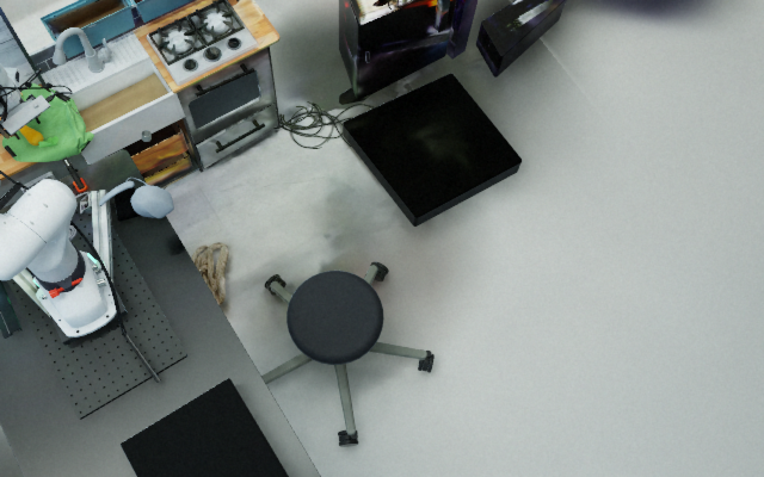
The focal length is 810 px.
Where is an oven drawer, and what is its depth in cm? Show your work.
Pixel: (236, 136)
Edges: (199, 156), (276, 116)
Size in the image = √((276 - 199)² + (156 - 116)²) = 87 px
Physical size ≈ 33.4 cm
Distance from the camera = focal length × physical size / size in the image = 810 × 33.4 / 87 = 311.0 cm
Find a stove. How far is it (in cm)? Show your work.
Pixel: (177, 49)
Edges: (161, 60), (242, 20)
Size in the image = √((242 - 161)² + (60 - 20)²) = 90 px
Physical size ≈ 29.5 cm
Distance from the camera = focal length × physical size / size in the image = 810 × 29.5 / 90 = 265.5 cm
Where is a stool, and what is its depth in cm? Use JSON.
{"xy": [346, 305], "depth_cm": 249.8}
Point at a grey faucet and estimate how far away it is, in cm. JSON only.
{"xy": [59, 60], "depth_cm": 243.9}
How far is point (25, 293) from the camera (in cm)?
214.9
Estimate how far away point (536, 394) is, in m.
2.83
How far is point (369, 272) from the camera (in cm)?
288.3
